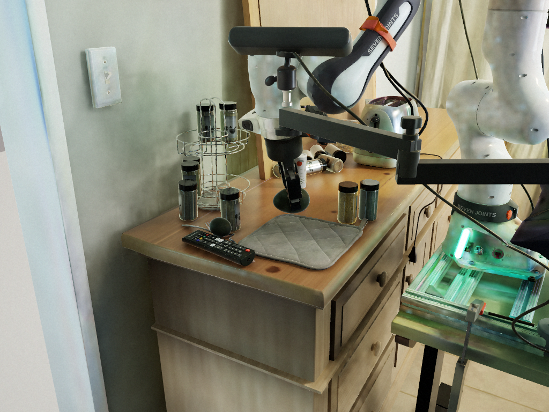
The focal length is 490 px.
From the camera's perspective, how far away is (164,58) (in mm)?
1137

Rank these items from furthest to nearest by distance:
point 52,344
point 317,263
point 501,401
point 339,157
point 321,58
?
point 501,401, point 339,157, point 52,344, point 317,263, point 321,58

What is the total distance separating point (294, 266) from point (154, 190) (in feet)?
1.451

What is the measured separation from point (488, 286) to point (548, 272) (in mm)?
179

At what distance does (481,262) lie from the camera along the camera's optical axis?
1.091m

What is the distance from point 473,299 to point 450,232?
0.533ft

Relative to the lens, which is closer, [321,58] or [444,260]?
[321,58]

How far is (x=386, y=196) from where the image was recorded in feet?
4.199

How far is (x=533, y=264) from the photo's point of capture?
3.489 feet

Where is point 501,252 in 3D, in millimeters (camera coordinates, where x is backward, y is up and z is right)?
(-1073, -103, 496)

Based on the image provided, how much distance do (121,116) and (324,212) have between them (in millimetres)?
514

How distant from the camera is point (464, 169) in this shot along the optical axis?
0.534 metres

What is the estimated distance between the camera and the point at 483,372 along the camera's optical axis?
195.6 cm

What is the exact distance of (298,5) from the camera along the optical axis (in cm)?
146.3

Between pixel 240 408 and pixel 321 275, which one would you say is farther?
pixel 240 408

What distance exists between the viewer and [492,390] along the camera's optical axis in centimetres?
186.3

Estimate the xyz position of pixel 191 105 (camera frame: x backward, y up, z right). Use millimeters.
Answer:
(-1252, 257, -212)

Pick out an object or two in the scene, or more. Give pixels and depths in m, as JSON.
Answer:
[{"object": "spice bottle", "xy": [350, 216], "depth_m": 1.107}, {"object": "wire rack", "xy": [213, 201], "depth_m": 1.234}, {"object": "grey quilted mat", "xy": [273, 243], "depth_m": 1.018}]
